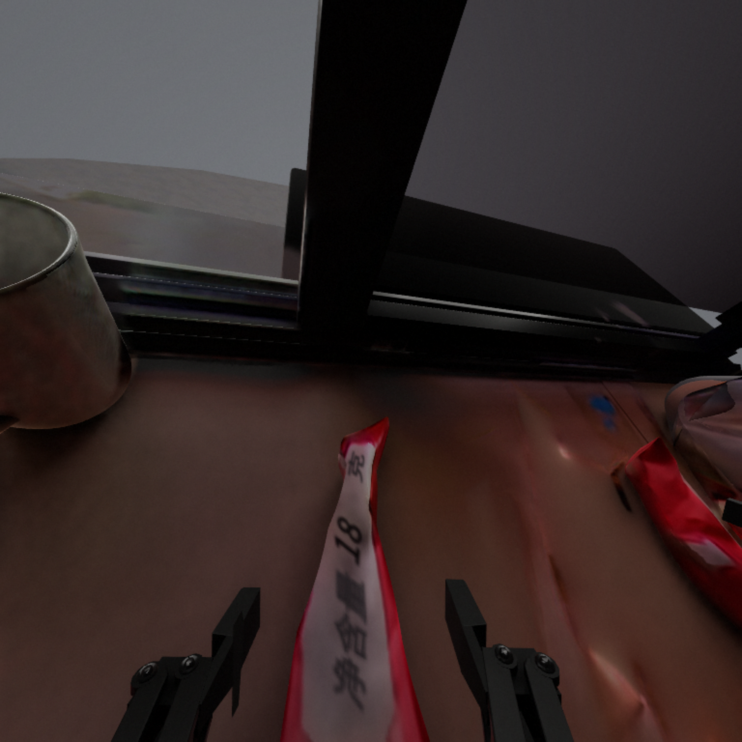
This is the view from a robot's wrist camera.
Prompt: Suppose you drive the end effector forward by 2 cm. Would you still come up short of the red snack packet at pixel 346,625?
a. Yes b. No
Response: b

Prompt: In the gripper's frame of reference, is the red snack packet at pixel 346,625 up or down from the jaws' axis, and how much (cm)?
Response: down by 1.7 cm

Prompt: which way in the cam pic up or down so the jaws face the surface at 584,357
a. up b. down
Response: a

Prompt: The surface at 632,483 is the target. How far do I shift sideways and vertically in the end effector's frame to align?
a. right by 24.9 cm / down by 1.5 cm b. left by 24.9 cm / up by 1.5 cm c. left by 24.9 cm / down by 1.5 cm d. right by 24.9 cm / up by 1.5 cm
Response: a

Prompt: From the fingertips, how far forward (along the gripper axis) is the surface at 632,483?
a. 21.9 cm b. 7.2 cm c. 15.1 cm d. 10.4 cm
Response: c

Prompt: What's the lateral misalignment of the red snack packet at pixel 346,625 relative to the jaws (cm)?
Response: left by 0.3 cm

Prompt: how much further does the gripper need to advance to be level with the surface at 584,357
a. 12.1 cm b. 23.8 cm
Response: b

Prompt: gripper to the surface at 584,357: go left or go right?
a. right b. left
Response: a

